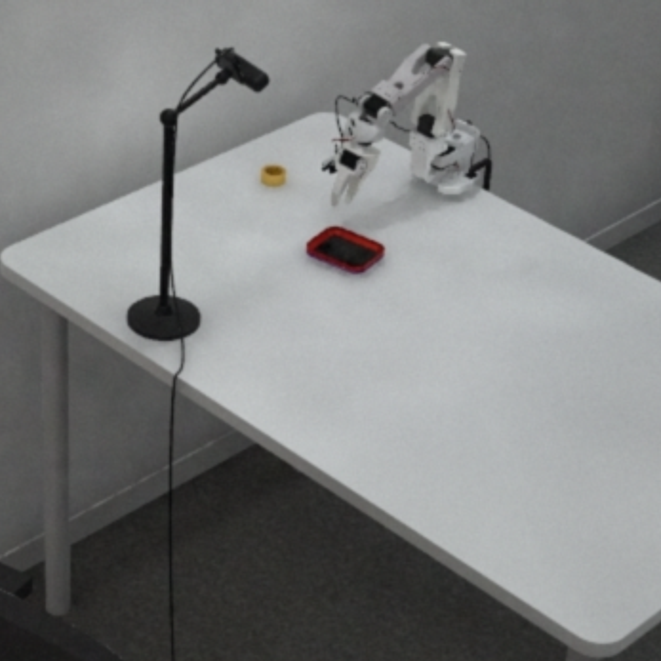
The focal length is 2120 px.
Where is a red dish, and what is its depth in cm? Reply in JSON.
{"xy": [336, 242], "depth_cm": 333.3}
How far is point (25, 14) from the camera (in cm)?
314.4
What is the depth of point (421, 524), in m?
2.798
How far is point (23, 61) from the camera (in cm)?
318.6
